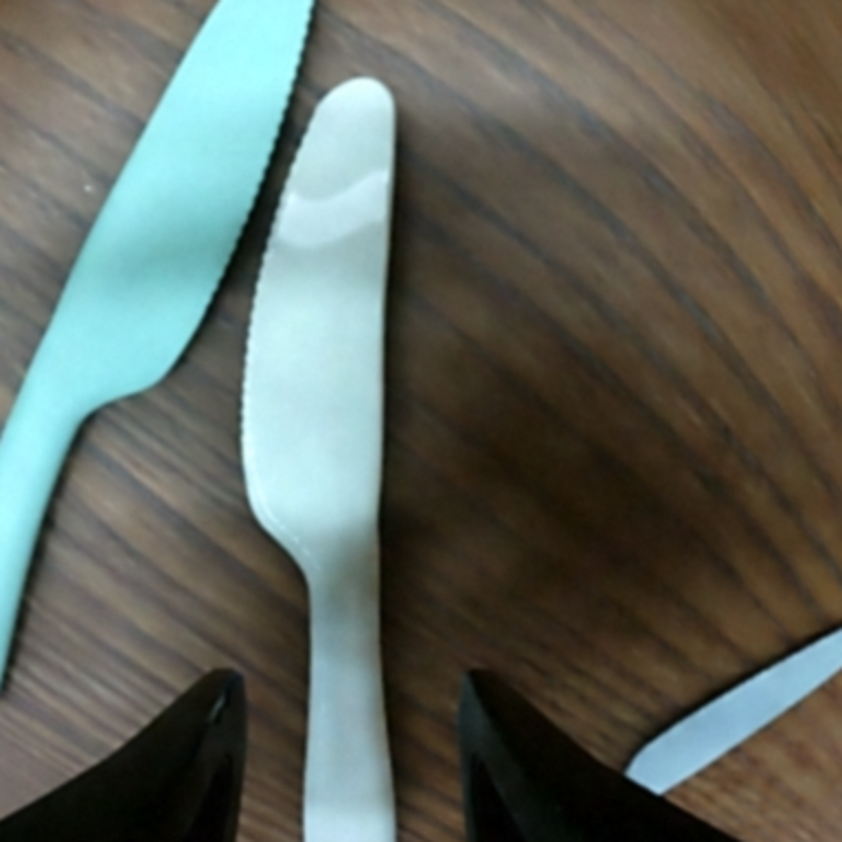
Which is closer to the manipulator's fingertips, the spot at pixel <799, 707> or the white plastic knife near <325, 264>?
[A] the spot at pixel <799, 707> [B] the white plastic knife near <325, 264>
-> B
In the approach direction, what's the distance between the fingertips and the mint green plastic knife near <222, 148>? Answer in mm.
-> 16 millimetres
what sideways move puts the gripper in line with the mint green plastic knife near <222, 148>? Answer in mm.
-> left 18 millimetres
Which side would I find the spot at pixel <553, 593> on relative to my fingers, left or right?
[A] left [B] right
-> B
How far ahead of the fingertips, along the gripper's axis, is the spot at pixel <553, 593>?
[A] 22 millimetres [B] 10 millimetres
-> A
